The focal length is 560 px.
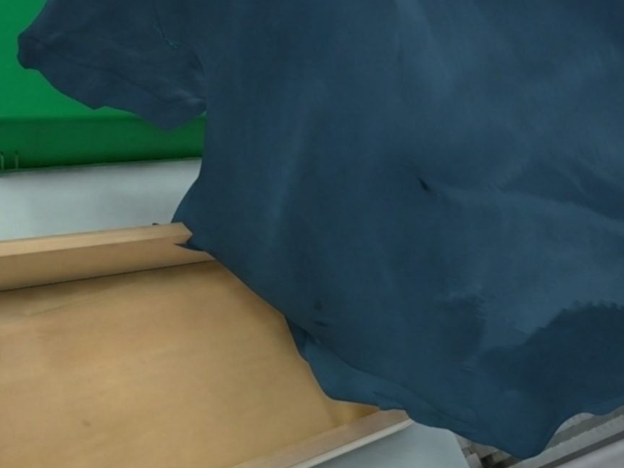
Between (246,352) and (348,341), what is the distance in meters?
0.129

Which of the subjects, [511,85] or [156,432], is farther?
[156,432]

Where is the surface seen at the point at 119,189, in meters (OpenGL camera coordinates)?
(-0.200, 0.046, -0.593)

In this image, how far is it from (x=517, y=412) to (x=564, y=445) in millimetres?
173

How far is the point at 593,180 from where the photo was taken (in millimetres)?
279

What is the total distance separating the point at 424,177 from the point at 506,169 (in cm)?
4.9

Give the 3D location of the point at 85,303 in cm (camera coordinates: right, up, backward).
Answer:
(-19.8, -6.1, -50.3)

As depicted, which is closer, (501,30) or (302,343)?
(501,30)

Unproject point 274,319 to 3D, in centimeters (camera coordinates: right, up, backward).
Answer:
(-3.7, -8.6, -56.9)

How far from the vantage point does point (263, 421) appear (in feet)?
1.648

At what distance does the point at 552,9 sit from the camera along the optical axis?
0.823 ft

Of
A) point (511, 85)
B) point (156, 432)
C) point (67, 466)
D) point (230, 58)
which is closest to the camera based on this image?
point (511, 85)

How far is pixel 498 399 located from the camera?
15.00 inches

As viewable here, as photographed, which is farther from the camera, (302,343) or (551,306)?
(302,343)

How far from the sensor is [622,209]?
278 mm

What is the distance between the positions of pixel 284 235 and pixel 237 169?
6.5 cm

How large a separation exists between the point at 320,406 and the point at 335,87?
317mm

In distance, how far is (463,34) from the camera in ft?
0.924

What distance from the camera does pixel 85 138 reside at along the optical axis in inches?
22.41

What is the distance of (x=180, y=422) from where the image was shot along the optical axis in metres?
0.474

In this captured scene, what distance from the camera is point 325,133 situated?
361 millimetres

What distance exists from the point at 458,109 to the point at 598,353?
17.4cm

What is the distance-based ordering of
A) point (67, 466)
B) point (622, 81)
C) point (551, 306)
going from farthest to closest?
point (67, 466)
point (551, 306)
point (622, 81)
